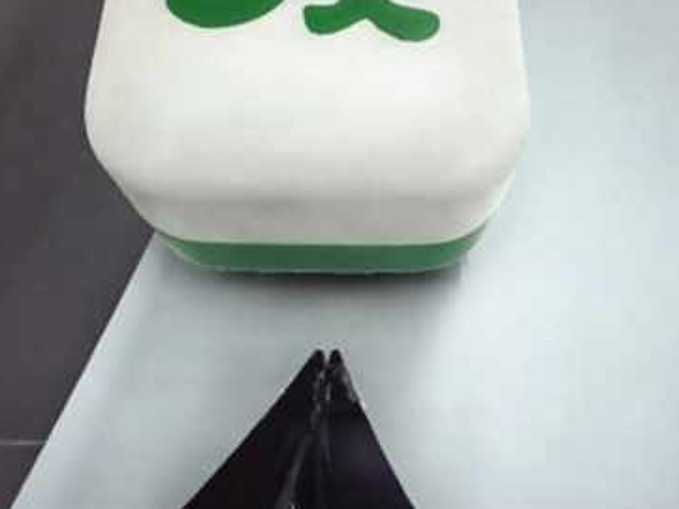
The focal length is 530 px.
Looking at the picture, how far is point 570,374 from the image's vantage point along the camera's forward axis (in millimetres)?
131

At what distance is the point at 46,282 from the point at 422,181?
2.095ft

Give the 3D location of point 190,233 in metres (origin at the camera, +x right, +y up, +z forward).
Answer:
(-0.030, 0.004, 0.114)

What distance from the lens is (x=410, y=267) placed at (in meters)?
0.127

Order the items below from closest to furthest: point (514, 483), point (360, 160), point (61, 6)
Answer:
point (360, 160) < point (514, 483) < point (61, 6)

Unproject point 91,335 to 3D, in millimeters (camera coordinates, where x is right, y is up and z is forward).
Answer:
(-334, -115, 738)

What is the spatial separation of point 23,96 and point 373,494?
589mm

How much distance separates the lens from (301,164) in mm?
96

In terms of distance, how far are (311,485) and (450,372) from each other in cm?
6.0

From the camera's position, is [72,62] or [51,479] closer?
[51,479]

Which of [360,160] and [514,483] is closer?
[360,160]

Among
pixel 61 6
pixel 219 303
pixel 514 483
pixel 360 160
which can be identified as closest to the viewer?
pixel 360 160

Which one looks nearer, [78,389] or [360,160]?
[360,160]

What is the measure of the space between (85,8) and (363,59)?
602mm

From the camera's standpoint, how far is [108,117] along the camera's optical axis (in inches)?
3.94

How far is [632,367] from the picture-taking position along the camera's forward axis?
0.130 m

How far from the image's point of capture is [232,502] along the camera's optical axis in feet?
0.224

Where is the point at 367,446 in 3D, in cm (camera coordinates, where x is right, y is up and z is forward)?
(0.5, -3.0, 7.8)

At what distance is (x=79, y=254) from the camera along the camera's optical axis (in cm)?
67.6

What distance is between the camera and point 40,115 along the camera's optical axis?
0.568 metres

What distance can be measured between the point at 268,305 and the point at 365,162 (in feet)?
0.200

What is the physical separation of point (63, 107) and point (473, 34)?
0.595 m

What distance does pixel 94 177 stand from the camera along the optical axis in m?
0.670
